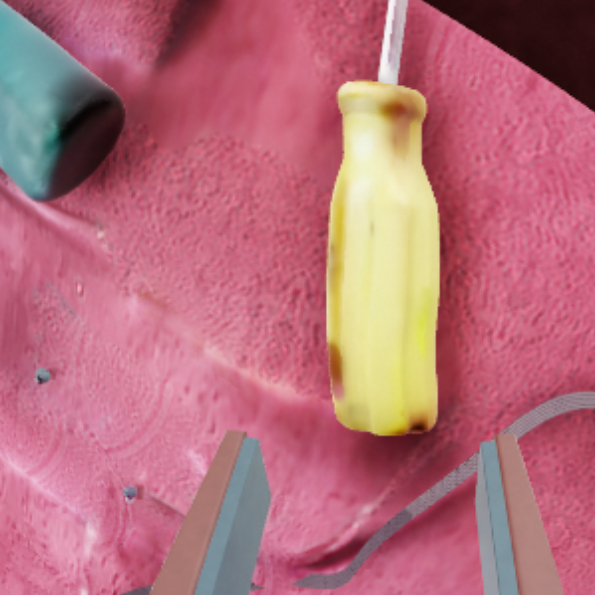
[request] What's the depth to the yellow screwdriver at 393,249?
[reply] 13.8 cm
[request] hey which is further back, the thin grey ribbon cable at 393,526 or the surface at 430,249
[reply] the thin grey ribbon cable at 393,526
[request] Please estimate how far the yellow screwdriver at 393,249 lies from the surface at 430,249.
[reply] 1.1 cm
